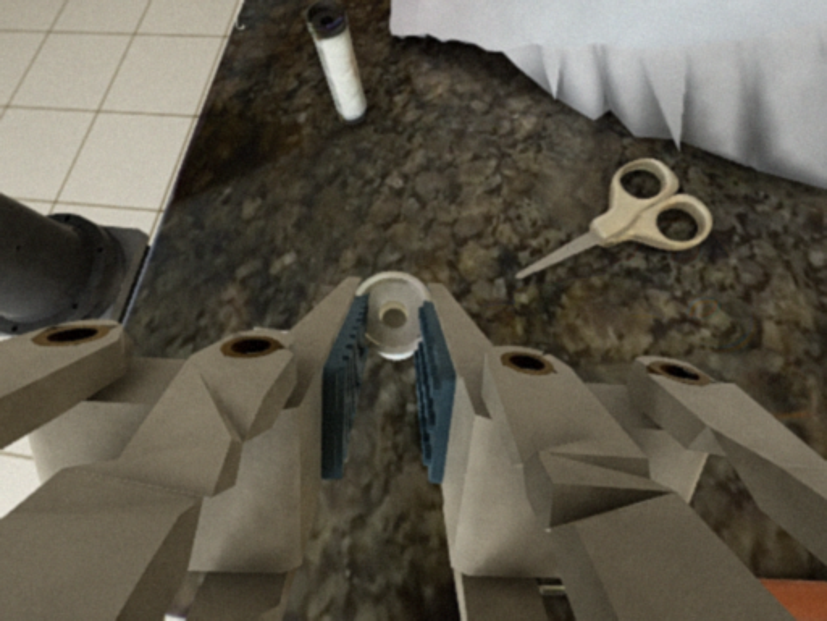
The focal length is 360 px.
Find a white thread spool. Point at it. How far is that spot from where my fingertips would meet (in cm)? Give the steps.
Where the fingertips would meet: pixel (392, 317), depth ≈ 10.1 cm
White thread spool: pixel (340, 54), depth ≈ 18.3 cm
Ahead = object depth - fingertip depth = 18.3 - 10.1 = 8.2 cm
Right of the fingertips ≈ -3.2 cm
Down from the fingertips ≈ -13.3 cm
Distance = √(ahead² + right² + down²) = √(8.2² + (-3.2)² + (-13.3)²) = 15.9 cm
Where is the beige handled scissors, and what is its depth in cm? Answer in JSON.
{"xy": [616, 220], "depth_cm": 18.6}
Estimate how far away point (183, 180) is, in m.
0.222
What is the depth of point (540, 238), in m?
0.194
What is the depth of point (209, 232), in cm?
21.0
